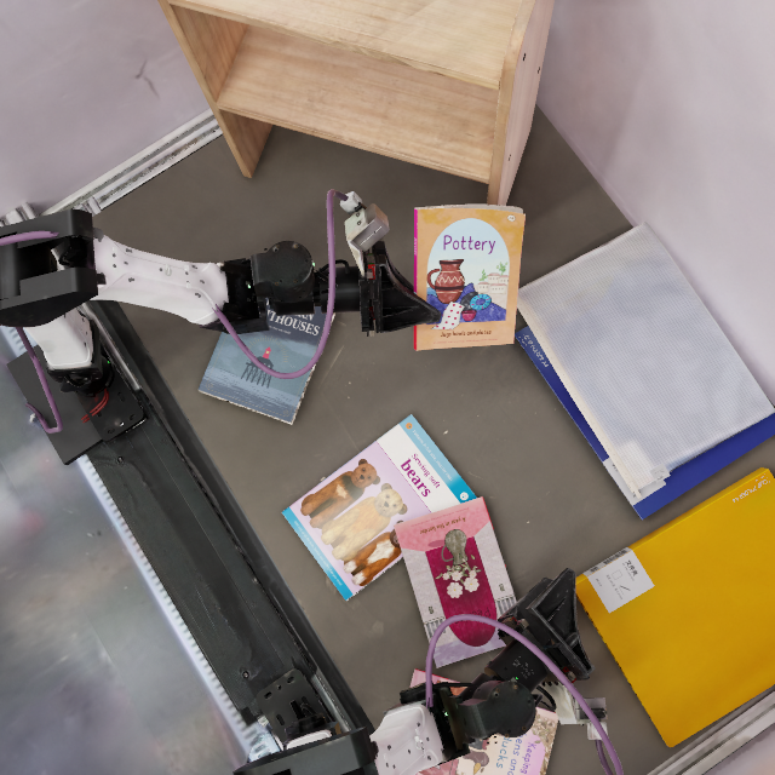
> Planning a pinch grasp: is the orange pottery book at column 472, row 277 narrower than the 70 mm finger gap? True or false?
False
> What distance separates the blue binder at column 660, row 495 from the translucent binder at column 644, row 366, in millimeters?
I'd say 183 mm.
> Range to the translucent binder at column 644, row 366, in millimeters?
The camera is 1231 mm from the translucent binder at column 644, row 366.
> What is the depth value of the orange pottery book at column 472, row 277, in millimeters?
About 1087 mm.
